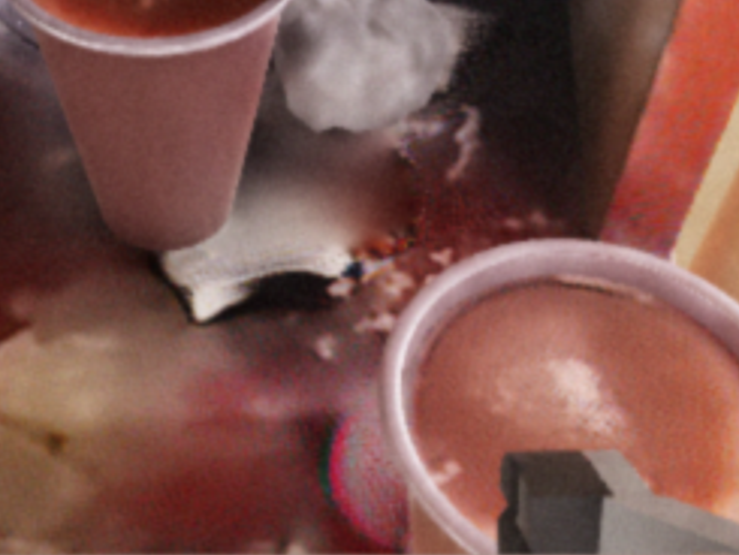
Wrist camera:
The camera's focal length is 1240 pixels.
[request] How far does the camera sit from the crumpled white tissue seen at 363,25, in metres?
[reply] The distance from the camera to the crumpled white tissue seen at 363,25 is 0.472 metres.
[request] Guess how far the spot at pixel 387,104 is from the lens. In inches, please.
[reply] From the viewpoint of this photo, the spot at pixel 387,104 is 18.6 inches away.
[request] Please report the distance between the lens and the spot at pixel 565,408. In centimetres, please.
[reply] From the viewpoint of this photo, the spot at pixel 565,408 is 28.3 centimetres away.
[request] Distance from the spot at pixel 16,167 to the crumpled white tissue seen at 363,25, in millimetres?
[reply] Between the crumpled white tissue seen at 363,25 and the spot at pixel 16,167, the distance is 142 millimetres.
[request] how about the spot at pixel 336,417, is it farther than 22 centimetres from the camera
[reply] yes
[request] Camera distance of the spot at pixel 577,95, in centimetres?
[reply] The spot at pixel 577,95 lies at roughly 50.5 centimetres from the camera.
